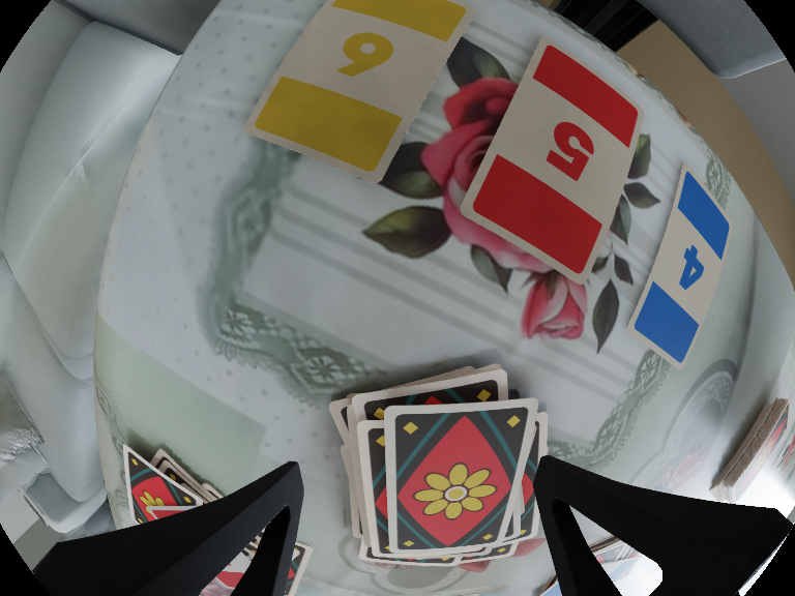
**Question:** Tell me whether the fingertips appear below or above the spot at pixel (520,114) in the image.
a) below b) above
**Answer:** a) below

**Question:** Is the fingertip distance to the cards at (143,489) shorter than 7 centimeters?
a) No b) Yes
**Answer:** a) No

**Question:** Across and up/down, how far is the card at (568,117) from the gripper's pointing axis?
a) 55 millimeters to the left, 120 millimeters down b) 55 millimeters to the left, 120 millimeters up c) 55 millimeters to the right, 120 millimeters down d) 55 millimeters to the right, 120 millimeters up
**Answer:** d) 55 millimeters to the right, 120 millimeters up

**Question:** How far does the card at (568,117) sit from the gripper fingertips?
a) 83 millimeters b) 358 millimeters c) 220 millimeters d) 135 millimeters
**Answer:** d) 135 millimeters

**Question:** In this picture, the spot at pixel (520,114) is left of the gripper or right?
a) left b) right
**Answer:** b) right

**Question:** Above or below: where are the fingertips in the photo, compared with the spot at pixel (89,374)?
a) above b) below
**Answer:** b) below

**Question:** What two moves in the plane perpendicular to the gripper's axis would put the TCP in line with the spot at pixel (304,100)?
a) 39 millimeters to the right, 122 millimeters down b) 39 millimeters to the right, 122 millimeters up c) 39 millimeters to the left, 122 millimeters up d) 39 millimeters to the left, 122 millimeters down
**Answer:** c) 39 millimeters to the left, 122 millimeters up

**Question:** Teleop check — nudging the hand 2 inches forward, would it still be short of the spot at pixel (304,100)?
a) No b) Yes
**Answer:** a) No

